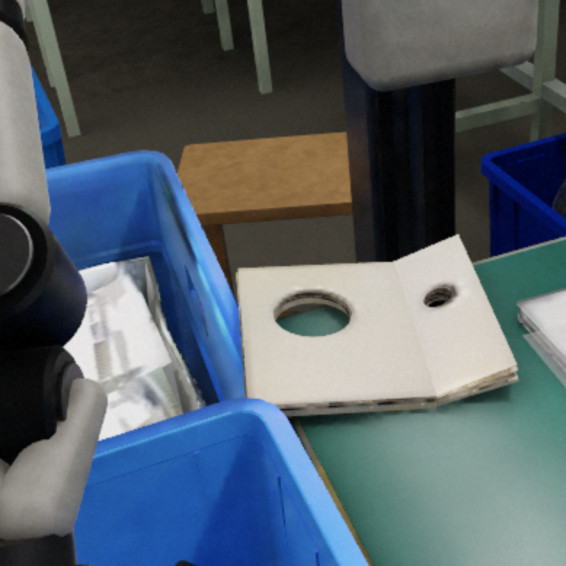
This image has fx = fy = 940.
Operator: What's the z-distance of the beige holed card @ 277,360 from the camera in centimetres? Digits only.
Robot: 61.8
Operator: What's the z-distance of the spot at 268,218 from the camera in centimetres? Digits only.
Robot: 143.8
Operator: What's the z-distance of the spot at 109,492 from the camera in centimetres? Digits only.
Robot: 55.1
